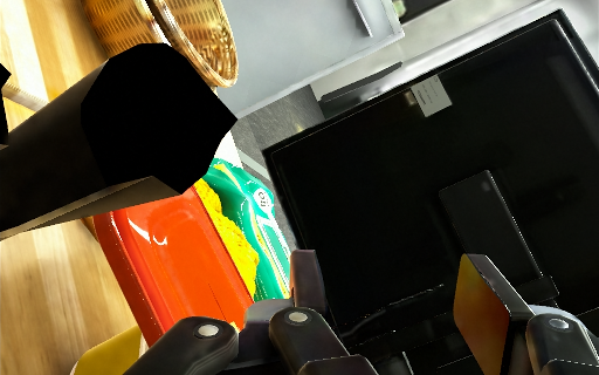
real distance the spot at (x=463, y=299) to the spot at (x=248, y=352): 7.3 cm.
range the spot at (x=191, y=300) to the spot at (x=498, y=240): 124.7 cm.
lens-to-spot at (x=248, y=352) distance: 11.9 cm.
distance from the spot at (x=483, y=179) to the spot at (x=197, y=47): 101.1 cm.
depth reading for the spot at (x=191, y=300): 27.1 cm.
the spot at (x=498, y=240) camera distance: 139.6 cm.
